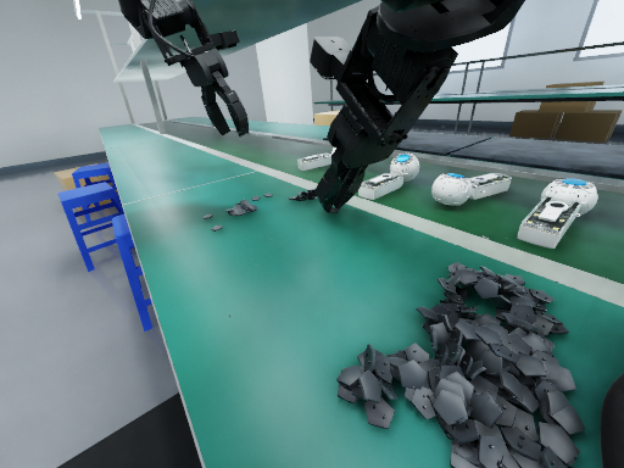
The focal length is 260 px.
What's the distance from my viewpoint to the white gadget at (564, 201)? Round it.
Looks like 38 cm.
distance from camera to the spot at pixel (371, 462)? Round it.
16 cm, roughly.
Let me know the depth of the spot at pixel (380, 271). Round it.
31 cm from the camera.
please estimate depth for the spot at pixel (57, 402)
Round it.
The depth is 94 cm.
